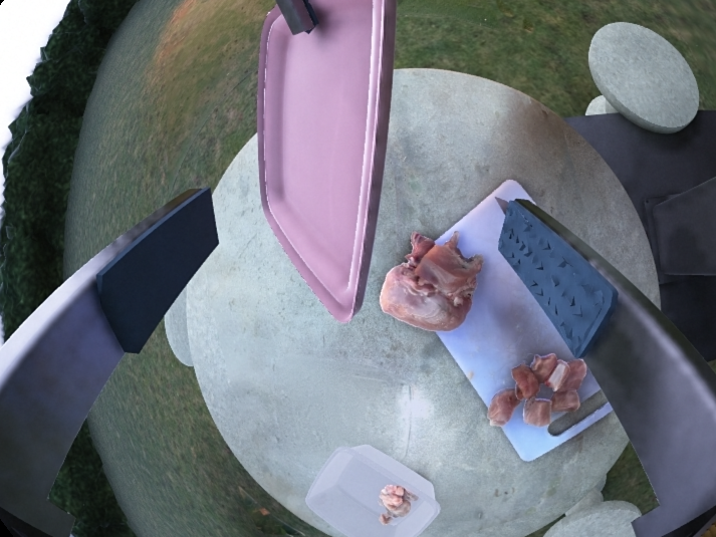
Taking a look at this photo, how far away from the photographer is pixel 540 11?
0.698 meters

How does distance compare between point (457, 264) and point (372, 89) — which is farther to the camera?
point (457, 264)

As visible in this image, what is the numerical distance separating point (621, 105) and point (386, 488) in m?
0.835

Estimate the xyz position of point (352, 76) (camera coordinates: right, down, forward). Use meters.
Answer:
(-0.003, -0.086, 0.119)

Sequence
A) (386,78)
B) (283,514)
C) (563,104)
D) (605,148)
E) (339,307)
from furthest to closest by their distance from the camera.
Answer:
(283,514)
(563,104)
(605,148)
(339,307)
(386,78)

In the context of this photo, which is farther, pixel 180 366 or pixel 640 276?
pixel 180 366

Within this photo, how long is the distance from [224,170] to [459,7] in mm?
1271

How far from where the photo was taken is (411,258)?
13.75 inches

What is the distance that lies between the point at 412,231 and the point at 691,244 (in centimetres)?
47.8

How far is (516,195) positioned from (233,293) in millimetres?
471

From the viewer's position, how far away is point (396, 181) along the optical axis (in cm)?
38.5

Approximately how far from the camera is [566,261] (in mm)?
60

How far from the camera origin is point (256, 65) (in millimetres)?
1286

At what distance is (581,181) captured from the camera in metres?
0.281

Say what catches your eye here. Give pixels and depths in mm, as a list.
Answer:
- rounded chicken chunk [502,409]: 298 mm
- white topped chicken chunk [551,380]: 275 mm
- clear plastic food container [359,474]: 404 mm
- pink plastic lid [315,88]: 153 mm
- square pink chicken chunk [541,411]: 282 mm

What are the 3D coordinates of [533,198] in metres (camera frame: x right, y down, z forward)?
(0.203, -0.081, 0.309)

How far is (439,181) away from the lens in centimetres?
36.0

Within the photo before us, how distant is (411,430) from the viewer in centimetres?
37.3
